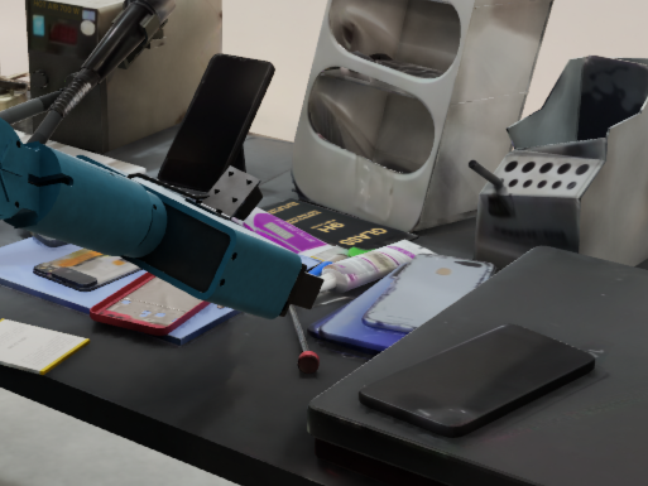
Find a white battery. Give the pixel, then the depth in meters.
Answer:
(32, 355), 1.004 meters

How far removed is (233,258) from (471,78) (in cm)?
51.0

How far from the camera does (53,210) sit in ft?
2.394

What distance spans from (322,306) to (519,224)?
182 mm

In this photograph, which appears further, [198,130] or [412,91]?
[198,130]

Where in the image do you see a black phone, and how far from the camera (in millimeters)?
(466,379), 866 millimeters

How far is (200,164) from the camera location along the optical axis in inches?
52.85

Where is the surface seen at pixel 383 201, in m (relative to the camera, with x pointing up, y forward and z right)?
(0.039, 1.274, 0.056)

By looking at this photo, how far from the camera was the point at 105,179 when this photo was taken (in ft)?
2.521

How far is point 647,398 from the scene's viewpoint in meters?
0.867

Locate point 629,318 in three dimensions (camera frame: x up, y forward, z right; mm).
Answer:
(-55, 979, 220)

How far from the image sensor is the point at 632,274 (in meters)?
1.055

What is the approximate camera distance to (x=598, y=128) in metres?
1.222

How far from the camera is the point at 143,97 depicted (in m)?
1.506

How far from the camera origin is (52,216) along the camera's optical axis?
0.733 meters

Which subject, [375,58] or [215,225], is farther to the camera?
[375,58]

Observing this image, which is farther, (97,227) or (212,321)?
(212,321)

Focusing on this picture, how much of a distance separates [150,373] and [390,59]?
51.0 centimetres

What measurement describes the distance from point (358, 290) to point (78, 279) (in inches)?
9.16
